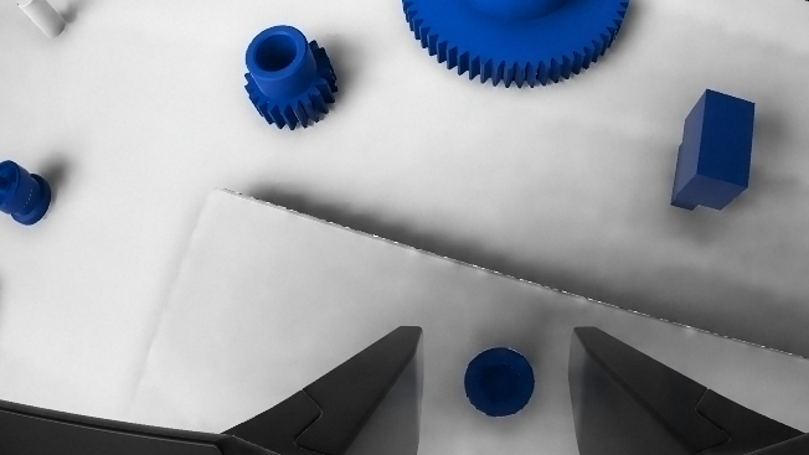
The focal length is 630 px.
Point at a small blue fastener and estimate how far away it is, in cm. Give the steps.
Pixel: (505, 387)
Edges: (464, 382), (534, 382)
Span in the image = 534 − 464 = 70 px
Real span ≈ 1.3 cm
Depth = focal length × real span ÷ span in the image = 630 × 1.3 ÷ 70 = 11.7 cm
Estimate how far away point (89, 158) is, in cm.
15.4
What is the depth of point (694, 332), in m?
0.128
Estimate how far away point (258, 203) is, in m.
0.136
